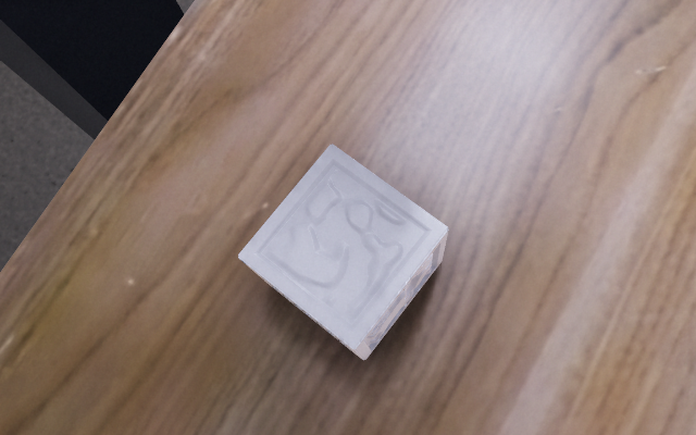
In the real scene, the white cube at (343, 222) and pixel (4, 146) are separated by 1.249m, point to point.
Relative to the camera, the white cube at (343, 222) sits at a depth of 0.236m.
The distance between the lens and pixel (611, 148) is 0.288m.
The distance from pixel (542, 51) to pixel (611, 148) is 0.053m.
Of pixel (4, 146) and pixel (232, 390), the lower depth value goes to pixel (232, 390).
